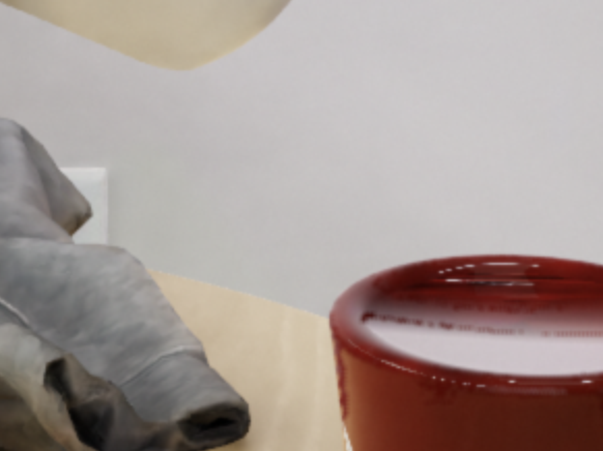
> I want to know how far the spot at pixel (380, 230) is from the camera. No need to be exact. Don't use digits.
One hundred eighty-six centimetres
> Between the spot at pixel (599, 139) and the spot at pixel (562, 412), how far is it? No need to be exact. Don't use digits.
One hundred thirty-four centimetres
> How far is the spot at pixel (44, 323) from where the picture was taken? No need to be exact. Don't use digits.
Seventy-seven centimetres
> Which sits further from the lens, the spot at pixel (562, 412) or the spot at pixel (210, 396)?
The spot at pixel (210, 396)
